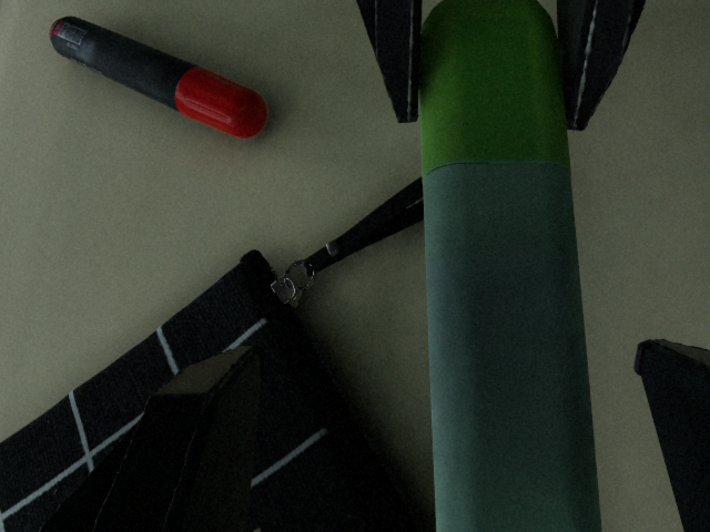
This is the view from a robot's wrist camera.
(1) From where this photo was taken, how far away is the marker located at <155, 65>?
Solution: 28.5 cm.
(2) distance camera the green highlighter located at <543, 478>
Solution: 11.3 cm.
(3) what's the real distance the green highlighter located at <543, 478> to pixel <7, 252>
Solution: 26.7 cm.
(4) please estimate depth for pixel <7, 252>
Solution: 31.3 cm.
